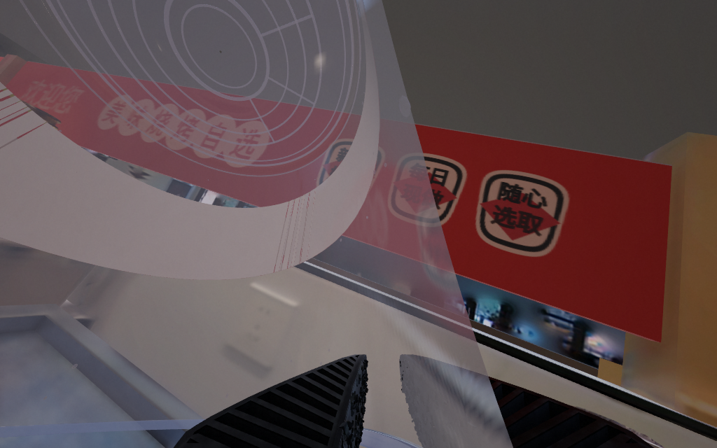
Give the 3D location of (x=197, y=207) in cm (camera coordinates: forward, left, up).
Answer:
(26.6, 19.6, 2.0)

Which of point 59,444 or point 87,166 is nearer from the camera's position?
point 59,444

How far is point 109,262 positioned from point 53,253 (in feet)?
0.107

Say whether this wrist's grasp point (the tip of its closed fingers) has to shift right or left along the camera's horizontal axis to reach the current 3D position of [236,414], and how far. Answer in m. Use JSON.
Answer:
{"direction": "left", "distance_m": 0.031}

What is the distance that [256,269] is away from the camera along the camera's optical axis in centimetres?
22.8

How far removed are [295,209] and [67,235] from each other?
7.59 inches

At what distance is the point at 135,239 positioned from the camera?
0.219m

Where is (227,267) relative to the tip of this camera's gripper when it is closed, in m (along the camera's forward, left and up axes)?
(0.157, 0.148, 0.006)

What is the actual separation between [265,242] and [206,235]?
7.0 cm

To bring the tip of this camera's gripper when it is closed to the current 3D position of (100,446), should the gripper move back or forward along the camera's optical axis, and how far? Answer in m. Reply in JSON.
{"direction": "forward", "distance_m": 0.099}

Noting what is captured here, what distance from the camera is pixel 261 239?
0.251m

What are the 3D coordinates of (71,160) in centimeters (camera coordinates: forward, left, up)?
(20.4, 26.9, 5.9)

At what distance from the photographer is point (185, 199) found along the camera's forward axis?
0.265m

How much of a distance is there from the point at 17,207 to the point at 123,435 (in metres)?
0.206

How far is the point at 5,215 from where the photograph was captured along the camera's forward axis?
16.6 centimetres

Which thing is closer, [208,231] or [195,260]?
[195,260]

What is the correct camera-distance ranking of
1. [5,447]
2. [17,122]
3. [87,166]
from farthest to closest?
1. [87,166]
2. [17,122]
3. [5,447]

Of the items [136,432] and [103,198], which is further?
[103,198]

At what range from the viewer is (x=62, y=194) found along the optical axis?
0.637 ft

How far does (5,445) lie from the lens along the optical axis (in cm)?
15.4

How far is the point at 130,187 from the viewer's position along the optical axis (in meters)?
0.235

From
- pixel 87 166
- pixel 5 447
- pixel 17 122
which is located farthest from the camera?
pixel 87 166

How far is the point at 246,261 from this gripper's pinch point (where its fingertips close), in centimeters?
20.6

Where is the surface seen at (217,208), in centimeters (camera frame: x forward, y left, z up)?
(27.4, 17.7, 2.0)

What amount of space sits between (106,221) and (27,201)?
45 millimetres

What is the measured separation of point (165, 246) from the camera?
229 mm

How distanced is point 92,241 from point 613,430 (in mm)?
328
